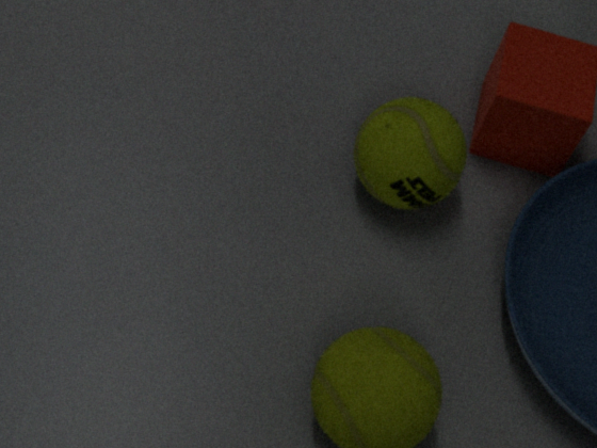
Question: Find which of pixel column 98, row 132 and the yellow tennis ball at column 366, row 401 lies farther from the camera. Answer in a sentence.
Answer: The more distant is pixel column 98, row 132.

Question: Find which of pixel column 196, row 306 and pixel column 317, row 26 lies farther from the camera. Answer in a sentence.
Answer: The more distant is pixel column 317, row 26.

Question: please estimate depth for pixel column 96, row 107
I need it in centimeters. Tell me briefly.
Answer: Close to 59.1 cm.

Question: Report the depth value at pixel column 510, row 405. I need it in centimeters. Tell me briefly.
Answer: Around 52.4 cm.

Question: Camera-to-pixel column 133, row 201 range in centimeters? Answer in a sentence.
Answer: The depth is 56.0 cm.

